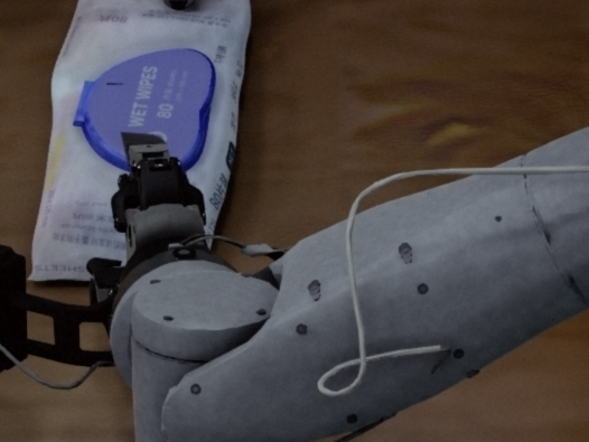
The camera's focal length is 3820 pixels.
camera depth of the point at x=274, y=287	1.94 metres.
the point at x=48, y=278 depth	2.19 metres.
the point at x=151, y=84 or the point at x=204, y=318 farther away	The point at x=151, y=84.
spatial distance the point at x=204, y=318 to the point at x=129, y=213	0.19 metres.
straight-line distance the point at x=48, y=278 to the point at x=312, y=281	0.37 metres.
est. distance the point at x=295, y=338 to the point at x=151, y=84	0.44 metres.
